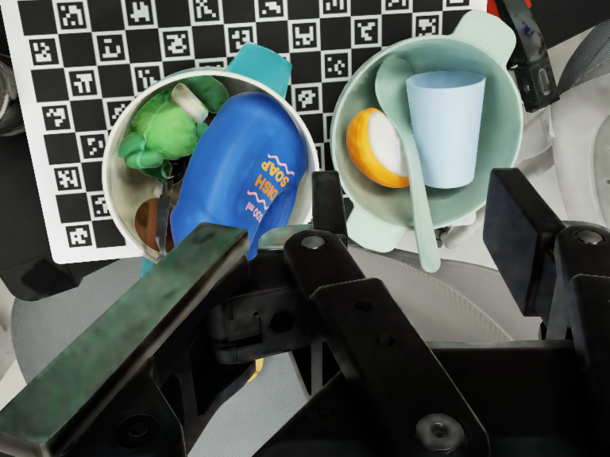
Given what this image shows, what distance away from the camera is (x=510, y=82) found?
0.383 m

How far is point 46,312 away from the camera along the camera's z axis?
816mm

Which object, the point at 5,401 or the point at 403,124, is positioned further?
the point at 5,401

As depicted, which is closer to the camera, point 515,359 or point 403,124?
point 515,359

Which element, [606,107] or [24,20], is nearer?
[24,20]

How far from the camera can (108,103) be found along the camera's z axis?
40.7 cm

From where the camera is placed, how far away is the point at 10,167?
0.469m

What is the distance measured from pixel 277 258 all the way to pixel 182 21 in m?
0.304

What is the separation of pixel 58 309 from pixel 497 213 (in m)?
0.754

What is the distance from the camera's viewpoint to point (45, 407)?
0.268 ft

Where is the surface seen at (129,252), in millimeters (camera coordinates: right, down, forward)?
(-120, 17, 442)

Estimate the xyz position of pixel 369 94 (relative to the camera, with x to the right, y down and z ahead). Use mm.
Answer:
(43, -88, 425)

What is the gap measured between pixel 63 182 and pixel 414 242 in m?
1.015

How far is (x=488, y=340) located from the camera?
1.532 feet

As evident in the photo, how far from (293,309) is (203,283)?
0.023 m

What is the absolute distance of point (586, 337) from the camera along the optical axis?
0.306ft

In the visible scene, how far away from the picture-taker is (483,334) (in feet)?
1.524
